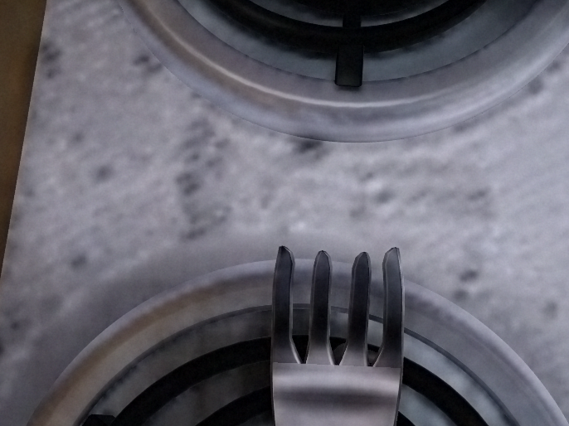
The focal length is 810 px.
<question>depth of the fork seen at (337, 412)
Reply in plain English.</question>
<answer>About 14.1 centimeters from the camera.</answer>
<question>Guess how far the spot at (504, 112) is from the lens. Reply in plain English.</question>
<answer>Around 19.7 centimeters.</answer>
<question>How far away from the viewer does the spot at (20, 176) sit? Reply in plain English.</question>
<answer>Somewhere near 20.1 centimeters.</answer>
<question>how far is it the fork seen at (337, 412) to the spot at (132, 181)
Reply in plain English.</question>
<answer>I get 8.6 centimeters.</answer>
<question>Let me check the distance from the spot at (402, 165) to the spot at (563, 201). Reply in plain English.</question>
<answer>Roughly 4.0 centimeters.</answer>
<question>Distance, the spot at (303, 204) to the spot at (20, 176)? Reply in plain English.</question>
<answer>Looks like 7.0 centimeters.</answer>
